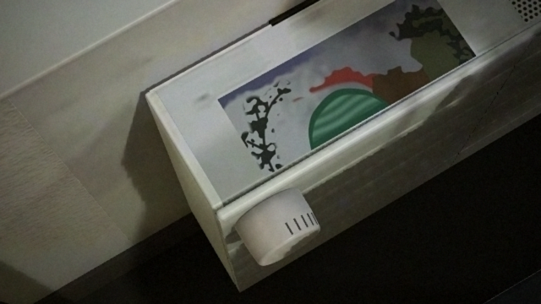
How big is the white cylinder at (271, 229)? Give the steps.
Real span ≈ 6.1 cm
Edge pixels: (246, 245), (310, 207)
Span in pixels = sqrt((310 - 246)^2 + (245 - 207)^2) = 74 px
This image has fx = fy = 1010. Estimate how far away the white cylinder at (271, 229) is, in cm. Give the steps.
Distance = focal length * real span / span in pixels = 1010 * 6.1 / 74 = 83.3 cm
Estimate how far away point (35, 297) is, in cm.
128.4
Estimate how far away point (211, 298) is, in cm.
140.3
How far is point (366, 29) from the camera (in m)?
0.844
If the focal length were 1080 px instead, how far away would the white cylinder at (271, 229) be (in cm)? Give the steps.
Distance = focal length * real span / span in pixels = 1080 * 6.1 / 74 = 89.0 cm
